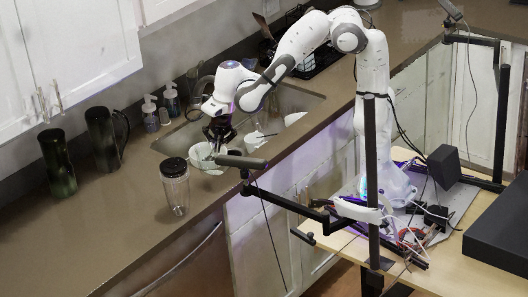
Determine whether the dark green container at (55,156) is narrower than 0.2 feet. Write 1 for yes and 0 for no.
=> 0
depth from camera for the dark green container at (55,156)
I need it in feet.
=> 10.1 feet
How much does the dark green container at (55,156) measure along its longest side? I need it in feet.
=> 0.9 feet
